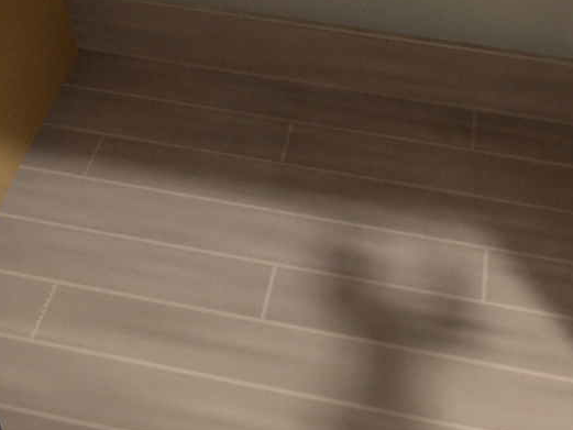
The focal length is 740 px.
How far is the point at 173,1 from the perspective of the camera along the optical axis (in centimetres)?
116.8

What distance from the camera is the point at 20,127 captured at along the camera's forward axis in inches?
43.97

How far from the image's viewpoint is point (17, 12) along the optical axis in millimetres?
1047

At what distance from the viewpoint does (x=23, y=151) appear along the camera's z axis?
1.14 meters

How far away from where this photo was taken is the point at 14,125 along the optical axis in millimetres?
1099

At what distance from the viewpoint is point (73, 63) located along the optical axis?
126.3 cm

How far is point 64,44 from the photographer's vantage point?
1216 millimetres

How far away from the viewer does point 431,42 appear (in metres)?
1.12
